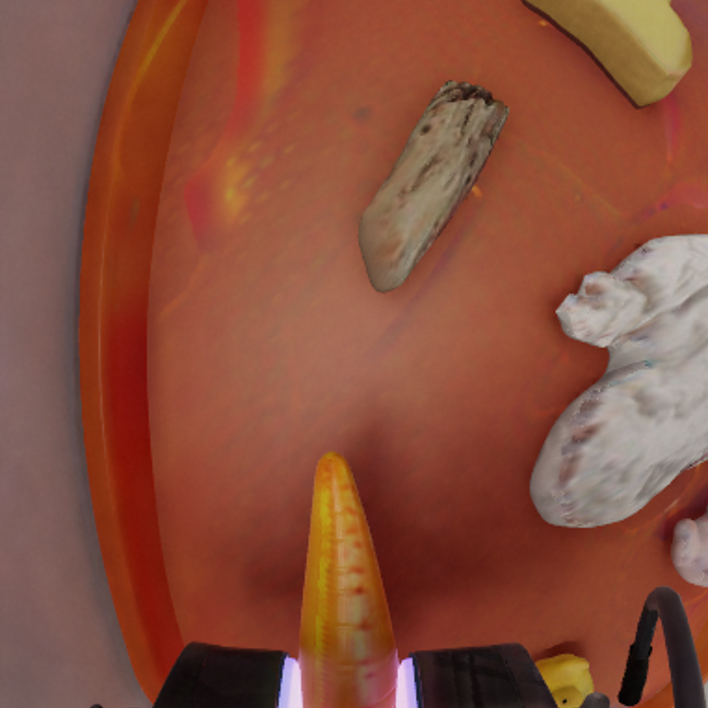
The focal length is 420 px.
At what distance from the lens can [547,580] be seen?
0.411 feet

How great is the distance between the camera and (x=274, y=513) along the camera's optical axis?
12.4 cm

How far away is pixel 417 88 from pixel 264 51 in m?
0.050

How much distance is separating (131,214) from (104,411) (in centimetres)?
5.9

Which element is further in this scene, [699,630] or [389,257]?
[699,630]

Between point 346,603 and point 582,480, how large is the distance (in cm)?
7.8

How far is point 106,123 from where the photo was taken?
100 mm

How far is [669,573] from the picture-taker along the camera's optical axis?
0.411 ft

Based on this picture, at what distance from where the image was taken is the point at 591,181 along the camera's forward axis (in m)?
0.113

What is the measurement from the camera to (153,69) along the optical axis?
10.2 cm

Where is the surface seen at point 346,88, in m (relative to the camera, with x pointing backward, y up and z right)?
(-0.112, 0.082, -0.002)

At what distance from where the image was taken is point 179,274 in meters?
0.117

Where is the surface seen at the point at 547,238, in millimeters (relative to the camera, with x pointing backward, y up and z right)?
(-115, 36, 58)

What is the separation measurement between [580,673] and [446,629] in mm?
64

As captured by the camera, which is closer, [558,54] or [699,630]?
[558,54]

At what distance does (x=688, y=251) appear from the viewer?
98mm
